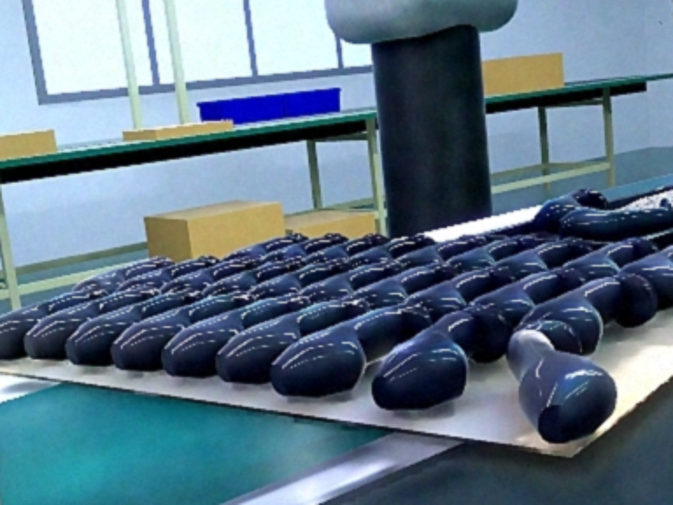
Q1. Answer this for the image: pixel column 666, row 488 closer to the camera than pixel column 223, row 377? (Y/N)
A1. Y.

Q2. What's the camera's distance to pixel column 554, row 291 in centimeters? Digits only.
A2. 54.9

Q3. Figure out whether pixel column 332, row 265 or pixel column 405, row 62 is nearer the camera.
A3. pixel column 332, row 265

Q4. Depth to pixel column 293, row 327, please. Use centimeters. Digits only.
A4. 50.0

Q5. Estimate depth: pixel column 326, row 433. Use centimeters. Digits only.
A5. 42.5

Q6. Not the pixel distance, the real one: how far is pixel column 293, row 327 from pixel column 326, row 433 in centimeters? Digits only.
A6. 8.7

Q7. distance pixel column 405, row 62 and pixel column 223, row 377
Use centimeters. Digits only.
A7. 70.2

